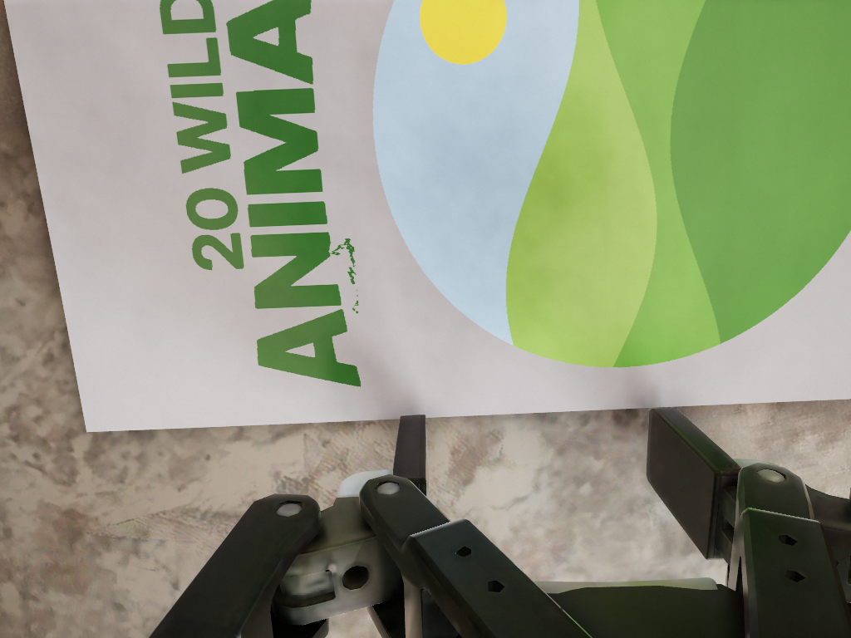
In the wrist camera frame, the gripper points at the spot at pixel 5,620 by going down.
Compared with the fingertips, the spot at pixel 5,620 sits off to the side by 0.161 m left.
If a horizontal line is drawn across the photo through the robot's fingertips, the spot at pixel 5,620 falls below it.
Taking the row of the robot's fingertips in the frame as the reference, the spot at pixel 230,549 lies below it.
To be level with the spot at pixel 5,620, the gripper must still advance 0.005 m.
